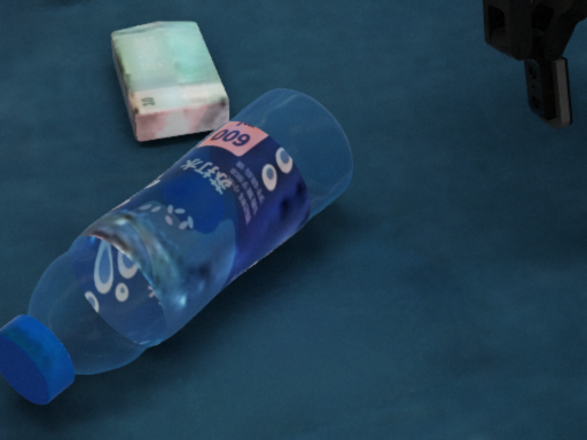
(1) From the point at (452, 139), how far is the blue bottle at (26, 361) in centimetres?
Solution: roughly 29.9 cm
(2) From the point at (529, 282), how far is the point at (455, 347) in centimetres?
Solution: roughly 6.1 cm
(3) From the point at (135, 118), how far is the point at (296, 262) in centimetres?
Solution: roughly 12.9 cm
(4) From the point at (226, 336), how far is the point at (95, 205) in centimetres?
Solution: roughly 11.9 cm
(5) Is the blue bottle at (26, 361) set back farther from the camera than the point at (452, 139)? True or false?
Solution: false
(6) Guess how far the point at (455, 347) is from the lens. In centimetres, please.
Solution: roughly 83.9 cm
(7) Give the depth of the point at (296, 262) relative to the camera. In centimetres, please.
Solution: roughly 87.9 cm
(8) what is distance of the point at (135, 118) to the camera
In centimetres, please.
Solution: roughly 92.9 cm
